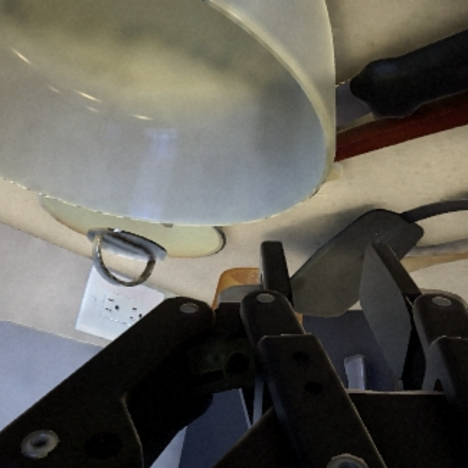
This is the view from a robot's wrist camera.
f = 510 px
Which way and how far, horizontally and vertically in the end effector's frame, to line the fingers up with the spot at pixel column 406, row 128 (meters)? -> 0.057 m right, then 0.027 m up.
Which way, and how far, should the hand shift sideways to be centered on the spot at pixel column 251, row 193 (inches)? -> 0.8 in left.
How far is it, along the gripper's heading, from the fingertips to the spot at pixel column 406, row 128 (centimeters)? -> 10.7 cm.
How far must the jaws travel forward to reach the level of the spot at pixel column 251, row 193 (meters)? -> 0.091 m.
